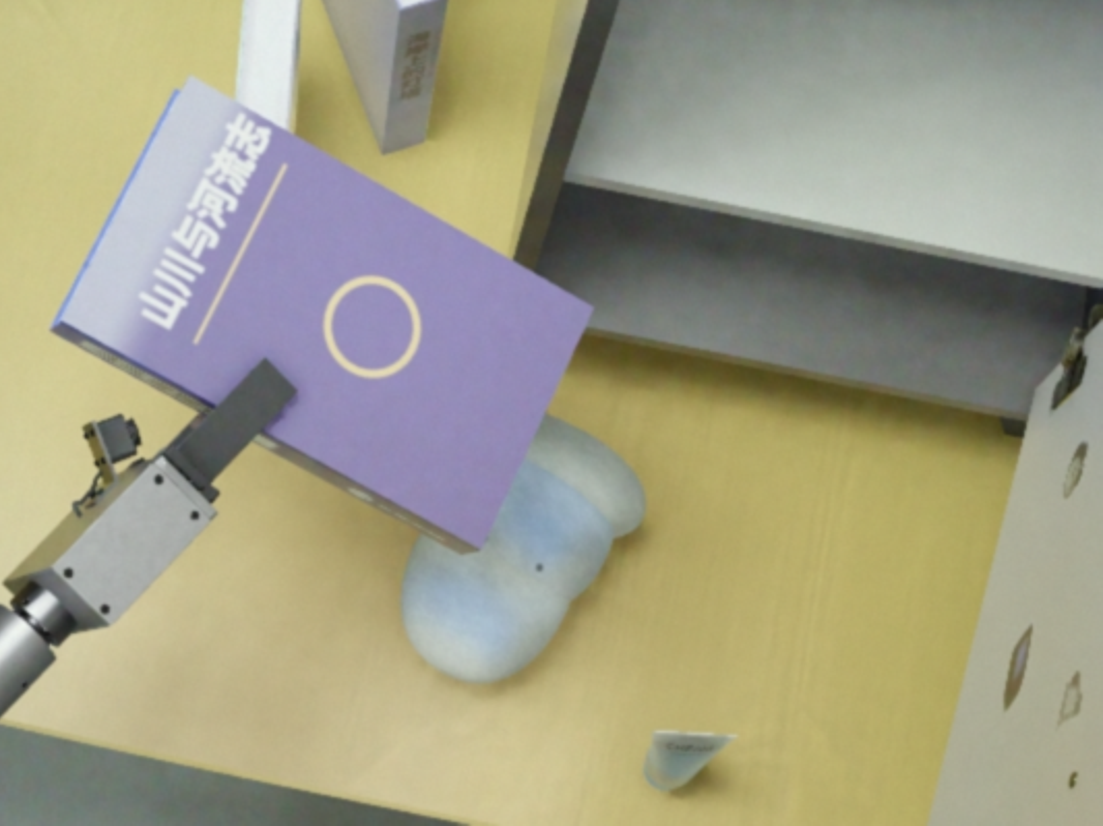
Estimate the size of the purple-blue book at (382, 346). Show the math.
True span ≈ 27.0 cm
Endpoints: (116, 201), (537, 430)
Apparent span = √((537 - 116)² + (430 - 201)²) = 479 px
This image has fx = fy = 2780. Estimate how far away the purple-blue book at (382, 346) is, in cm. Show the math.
Distance = focal length × true span / apparent span = 2780 × 27.0 / 479 = 156.7 cm
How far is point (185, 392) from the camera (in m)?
1.518
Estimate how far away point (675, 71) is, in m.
1.673
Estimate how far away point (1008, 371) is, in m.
1.850
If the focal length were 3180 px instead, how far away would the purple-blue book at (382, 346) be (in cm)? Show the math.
Distance = focal length × true span / apparent span = 3180 × 27.0 / 479 = 179.2 cm
